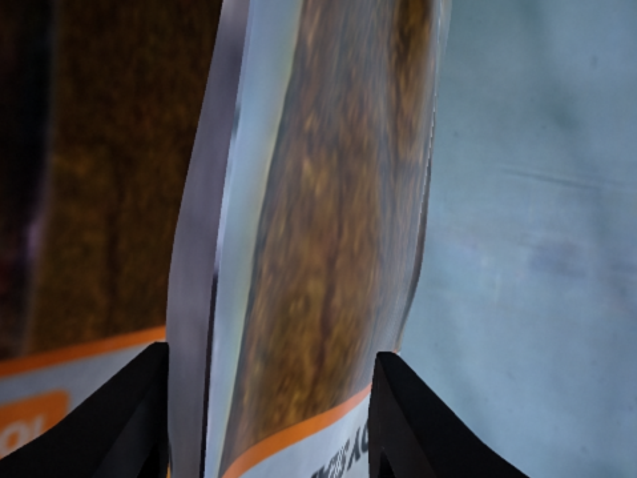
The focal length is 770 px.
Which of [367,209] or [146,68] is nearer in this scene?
[367,209]

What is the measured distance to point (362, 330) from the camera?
155 mm

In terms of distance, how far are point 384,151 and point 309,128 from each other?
0.152 feet

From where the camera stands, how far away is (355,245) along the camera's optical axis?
144 mm

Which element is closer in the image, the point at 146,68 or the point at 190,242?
the point at 190,242

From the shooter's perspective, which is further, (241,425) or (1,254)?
(1,254)

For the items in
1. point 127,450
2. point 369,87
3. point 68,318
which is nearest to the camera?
point 127,450

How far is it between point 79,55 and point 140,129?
0.074ft

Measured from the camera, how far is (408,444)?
87mm

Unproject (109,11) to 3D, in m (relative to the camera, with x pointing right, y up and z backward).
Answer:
(-0.046, 0.051, -0.172)

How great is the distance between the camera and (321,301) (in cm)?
13.5

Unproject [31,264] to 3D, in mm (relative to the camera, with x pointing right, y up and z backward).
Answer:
(-62, -5, -168)

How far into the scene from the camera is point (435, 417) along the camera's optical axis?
0.089 metres

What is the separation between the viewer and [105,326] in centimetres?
18.7

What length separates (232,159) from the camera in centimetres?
8.5

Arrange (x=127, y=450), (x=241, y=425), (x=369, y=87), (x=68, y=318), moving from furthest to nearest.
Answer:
1. (x=68, y=318)
2. (x=369, y=87)
3. (x=241, y=425)
4. (x=127, y=450)

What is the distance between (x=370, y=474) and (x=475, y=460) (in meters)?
0.039

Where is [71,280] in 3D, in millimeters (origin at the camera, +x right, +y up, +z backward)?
(-56, -9, -176)

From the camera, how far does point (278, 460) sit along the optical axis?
0.442ft

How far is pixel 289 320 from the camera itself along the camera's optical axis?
0.412 ft

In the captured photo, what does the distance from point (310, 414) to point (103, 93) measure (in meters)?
0.086

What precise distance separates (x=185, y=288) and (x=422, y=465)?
0.131 ft

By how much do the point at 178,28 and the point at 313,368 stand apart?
9.6 cm
